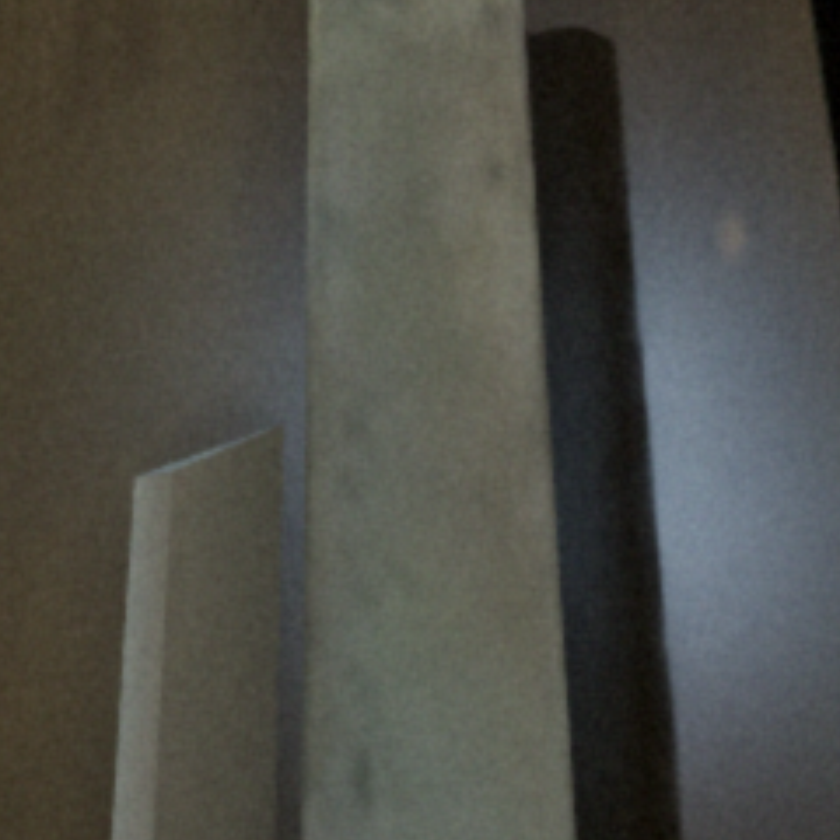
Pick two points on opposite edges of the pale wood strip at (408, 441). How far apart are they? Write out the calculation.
True size: about 2.0 cm
Edges: (304, 441), (548, 441)
Size in pixels = 548 - 304 = 244 px
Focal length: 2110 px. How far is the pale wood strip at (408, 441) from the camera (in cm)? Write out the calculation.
Distance from the camera = focal length * true size / size in pixels = 2110 * 2.0 / 244 = 17.3 cm
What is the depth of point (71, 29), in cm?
24.7
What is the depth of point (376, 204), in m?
0.188
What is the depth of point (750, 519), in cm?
19.4
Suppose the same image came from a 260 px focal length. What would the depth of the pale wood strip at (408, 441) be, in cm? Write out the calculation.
Distance from the camera = focal length * true size / size in pixels = 260 * 2.0 / 244 = 2.1 cm
